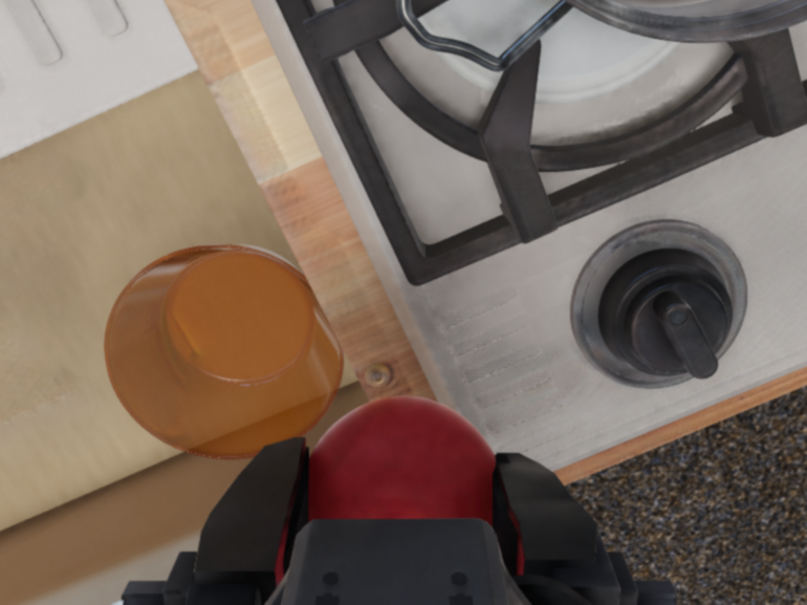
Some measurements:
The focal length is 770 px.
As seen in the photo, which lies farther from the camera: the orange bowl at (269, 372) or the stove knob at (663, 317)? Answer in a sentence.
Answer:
Of the orange bowl at (269, 372) and the stove knob at (663, 317), the one sitting further away is the orange bowl.
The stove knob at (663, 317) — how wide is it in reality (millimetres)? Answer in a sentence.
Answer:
The stove knob at (663, 317) is roughly 35 millimeters across.
